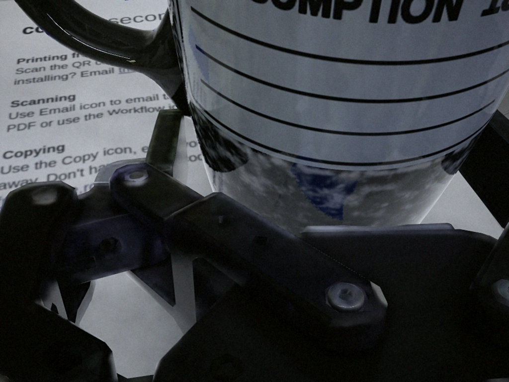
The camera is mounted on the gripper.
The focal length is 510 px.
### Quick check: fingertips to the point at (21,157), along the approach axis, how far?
About 4.2 cm.

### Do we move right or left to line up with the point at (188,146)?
Left.

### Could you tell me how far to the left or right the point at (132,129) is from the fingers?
7.2 cm to the left.

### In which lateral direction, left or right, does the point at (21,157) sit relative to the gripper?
Left.

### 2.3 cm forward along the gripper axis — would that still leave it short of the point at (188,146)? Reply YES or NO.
YES.

